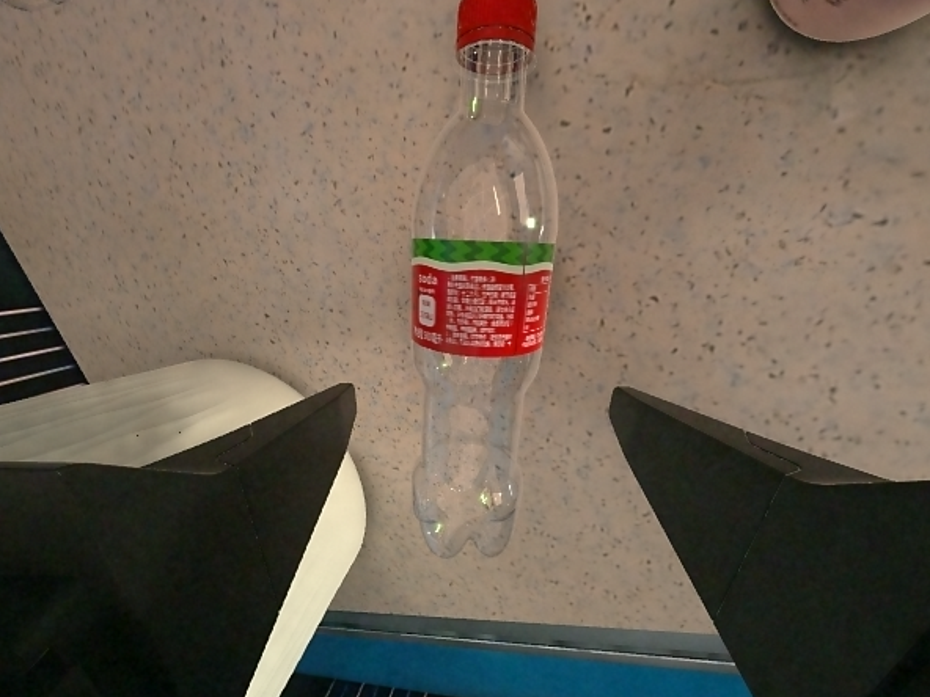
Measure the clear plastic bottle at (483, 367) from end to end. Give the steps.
Real size ~ 21.8 cm
Opposite edges: (483, 27), (483, 555)
Apparent size = 555 - 27 = 528 px
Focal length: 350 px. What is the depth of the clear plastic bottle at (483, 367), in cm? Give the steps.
Depth = focal length * real size / apparent size = 350 * 21.8 / 528 = 14.5 cm
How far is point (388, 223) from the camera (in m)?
0.198
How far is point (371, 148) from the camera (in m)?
0.188
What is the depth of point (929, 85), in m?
0.125
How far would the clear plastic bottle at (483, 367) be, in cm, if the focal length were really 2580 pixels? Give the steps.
Depth = focal length * real size / apparent size = 2580 * 21.8 / 528 = 106.5 cm
